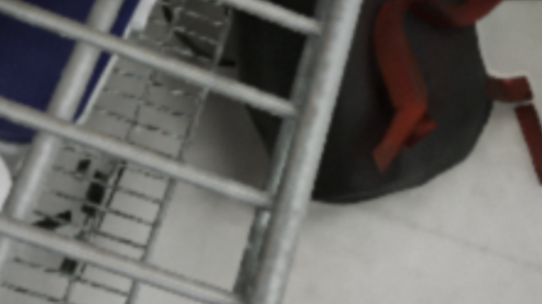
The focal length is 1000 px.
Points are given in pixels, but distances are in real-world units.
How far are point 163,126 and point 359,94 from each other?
0.824ft

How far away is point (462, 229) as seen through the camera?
3.397 feet

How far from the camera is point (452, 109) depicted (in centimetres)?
94.7

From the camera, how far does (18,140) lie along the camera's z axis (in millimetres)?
598

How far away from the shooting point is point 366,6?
81.8 centimetres

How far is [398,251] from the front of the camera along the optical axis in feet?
3.301

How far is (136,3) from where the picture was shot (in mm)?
654

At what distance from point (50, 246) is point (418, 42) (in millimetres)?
754

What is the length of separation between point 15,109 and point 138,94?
82.9 cm

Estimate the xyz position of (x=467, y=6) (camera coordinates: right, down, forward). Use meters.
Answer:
(0.185, -0.137, 0.928)

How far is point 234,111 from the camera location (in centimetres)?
102.2

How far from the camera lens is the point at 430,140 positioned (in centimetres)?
91.1

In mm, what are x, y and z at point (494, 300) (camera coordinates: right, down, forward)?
(226, 150, 1012)

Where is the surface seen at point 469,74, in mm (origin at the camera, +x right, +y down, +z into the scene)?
(196, -76, 972)

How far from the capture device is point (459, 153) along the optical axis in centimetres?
99.9
